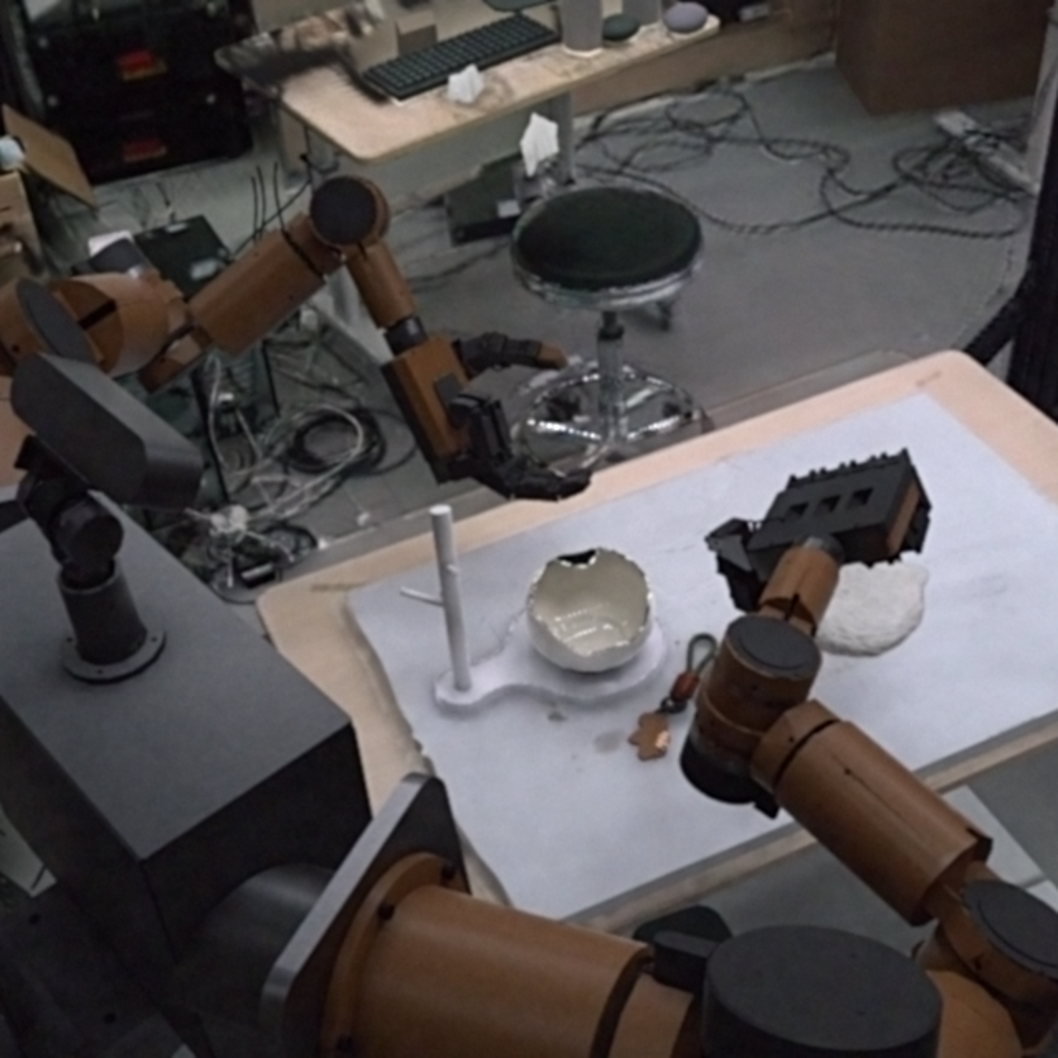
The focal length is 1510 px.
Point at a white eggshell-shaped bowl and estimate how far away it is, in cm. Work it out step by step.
Pixel: (571, 629)
Endpoints: (525, 626), (654, 596)
Size in pixels = √((654 - 525)² + (626 - 596)²) = 132 px
Real size ≈ 13.7 cm
Depth = focal length · real size / size in pixels = 1510 · 13.7 / 132 = 156.7 cm
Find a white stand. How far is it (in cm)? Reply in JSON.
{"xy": [509, 673], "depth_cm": 160.7}
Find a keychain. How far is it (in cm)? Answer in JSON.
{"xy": [653, 733], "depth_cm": 153.7}
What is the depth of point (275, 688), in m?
0.975
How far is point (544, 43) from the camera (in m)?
2.802
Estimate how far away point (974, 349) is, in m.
2.709
